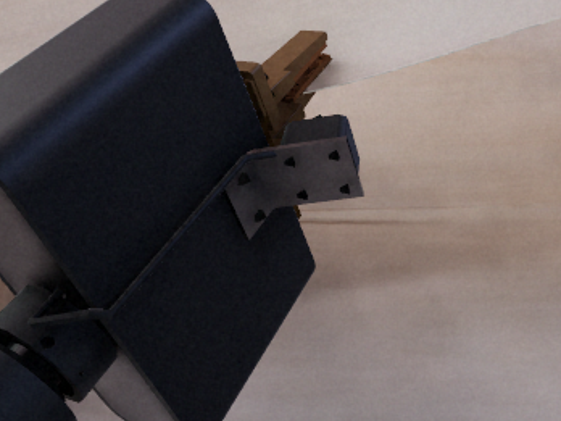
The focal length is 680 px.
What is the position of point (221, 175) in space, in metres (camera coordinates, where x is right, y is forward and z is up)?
(-0.020, 0.234, 0.012)

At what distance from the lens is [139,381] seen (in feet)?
0.757

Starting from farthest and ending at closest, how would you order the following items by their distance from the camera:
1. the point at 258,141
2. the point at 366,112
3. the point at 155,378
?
1. the point at 366,112
2. the point at 258,141
3. the point at 155,378

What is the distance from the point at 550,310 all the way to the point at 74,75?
10.19 inches

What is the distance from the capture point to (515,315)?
339 millimetres

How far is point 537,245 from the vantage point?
37.2 cm

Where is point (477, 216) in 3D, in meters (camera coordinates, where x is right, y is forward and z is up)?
(0.117, 0.397, -0.004)

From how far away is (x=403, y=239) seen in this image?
1.277 feet

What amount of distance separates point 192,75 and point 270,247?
0.080 meters

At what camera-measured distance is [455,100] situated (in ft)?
1.632

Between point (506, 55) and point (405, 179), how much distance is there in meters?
0.187

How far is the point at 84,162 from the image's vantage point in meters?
0.187

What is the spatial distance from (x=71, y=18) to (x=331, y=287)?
21.6 cm

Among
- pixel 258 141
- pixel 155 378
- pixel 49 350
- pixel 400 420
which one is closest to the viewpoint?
pixel 49 350

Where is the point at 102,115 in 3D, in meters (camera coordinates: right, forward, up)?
(-0.048, 0.188, 0.026)

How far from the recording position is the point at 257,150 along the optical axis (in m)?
0.239

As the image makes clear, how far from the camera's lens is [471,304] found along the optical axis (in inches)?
13.71

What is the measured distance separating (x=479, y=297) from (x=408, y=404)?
0.237 feet

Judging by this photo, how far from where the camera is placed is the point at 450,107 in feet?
1.613

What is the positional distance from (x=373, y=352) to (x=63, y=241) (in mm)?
190

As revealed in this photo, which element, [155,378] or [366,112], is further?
[366,112]

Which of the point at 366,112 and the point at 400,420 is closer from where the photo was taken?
the point at 400,420
